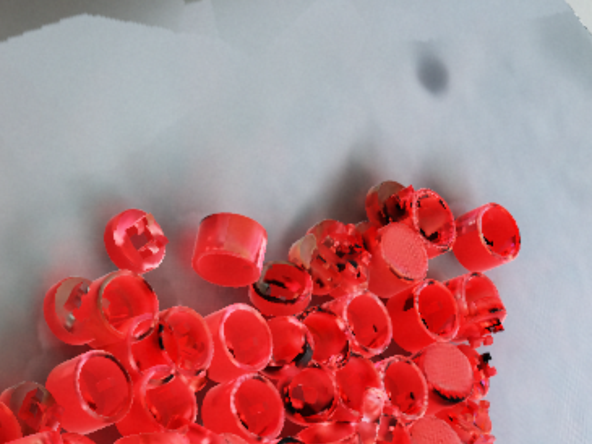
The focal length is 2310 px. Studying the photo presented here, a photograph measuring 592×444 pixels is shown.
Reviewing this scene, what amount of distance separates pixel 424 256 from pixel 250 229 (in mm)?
55

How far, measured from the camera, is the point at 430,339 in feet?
1.67

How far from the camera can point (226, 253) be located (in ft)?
1.54

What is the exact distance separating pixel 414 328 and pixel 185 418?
7.5 centimetres

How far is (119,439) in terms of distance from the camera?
0.44 m

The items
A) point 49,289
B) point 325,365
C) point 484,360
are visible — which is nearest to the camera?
point 49,289

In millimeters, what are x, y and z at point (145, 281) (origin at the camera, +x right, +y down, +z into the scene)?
(-30, 12, 454)

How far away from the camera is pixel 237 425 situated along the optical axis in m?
0.46

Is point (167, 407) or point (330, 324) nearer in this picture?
point (167, 407)

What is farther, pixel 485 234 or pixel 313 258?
pixel 485 234

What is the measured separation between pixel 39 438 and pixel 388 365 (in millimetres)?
102

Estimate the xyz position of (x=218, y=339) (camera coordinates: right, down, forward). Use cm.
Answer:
(-1.6, 2.4, 46.5)

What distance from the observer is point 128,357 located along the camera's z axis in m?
0.45

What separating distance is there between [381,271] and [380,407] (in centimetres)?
4.2

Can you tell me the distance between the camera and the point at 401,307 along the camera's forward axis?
51.0 cm

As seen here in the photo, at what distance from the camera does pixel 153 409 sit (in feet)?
1.49

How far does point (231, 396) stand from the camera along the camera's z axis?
46.2 cm
